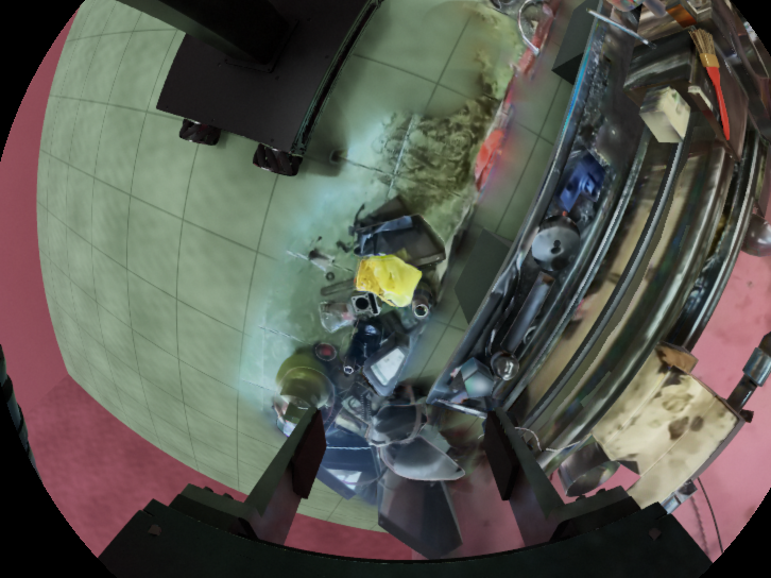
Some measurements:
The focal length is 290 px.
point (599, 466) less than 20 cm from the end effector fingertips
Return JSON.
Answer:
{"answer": false}
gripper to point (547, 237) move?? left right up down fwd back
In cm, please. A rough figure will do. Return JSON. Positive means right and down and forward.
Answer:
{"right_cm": 24, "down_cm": -10, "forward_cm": 35}
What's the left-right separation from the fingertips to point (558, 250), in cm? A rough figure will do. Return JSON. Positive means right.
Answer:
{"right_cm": 27}
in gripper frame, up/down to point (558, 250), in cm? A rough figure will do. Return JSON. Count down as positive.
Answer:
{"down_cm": -7}
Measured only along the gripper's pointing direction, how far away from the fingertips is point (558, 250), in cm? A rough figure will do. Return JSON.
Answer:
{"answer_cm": 35}
